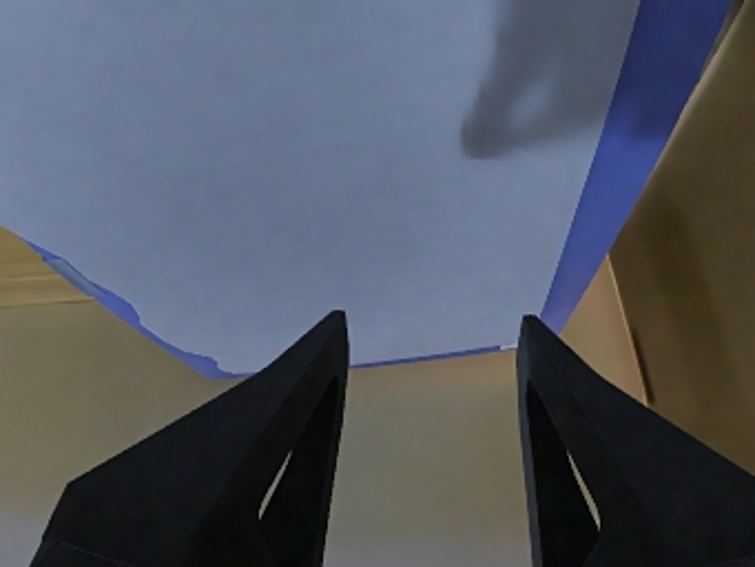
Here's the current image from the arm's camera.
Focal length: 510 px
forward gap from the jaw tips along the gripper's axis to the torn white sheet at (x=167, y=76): 1.8 cm.
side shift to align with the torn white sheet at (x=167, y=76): 6.2 cm to the left.
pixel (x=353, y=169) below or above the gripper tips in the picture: Above.
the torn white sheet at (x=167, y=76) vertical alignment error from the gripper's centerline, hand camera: 5.8 cm up.
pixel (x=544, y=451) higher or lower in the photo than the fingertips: Lower.
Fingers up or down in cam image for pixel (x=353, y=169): Up.
